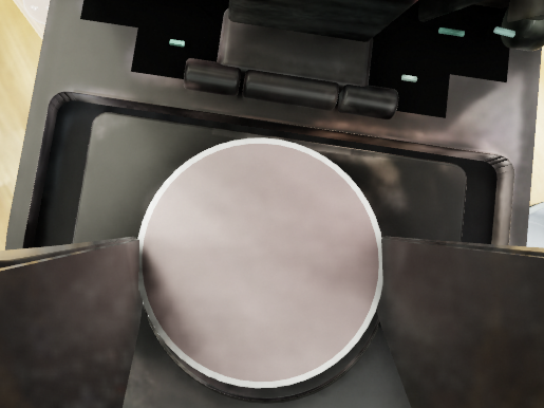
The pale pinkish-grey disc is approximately 4.9 cm in width.
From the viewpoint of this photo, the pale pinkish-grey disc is 10.1 cm away.
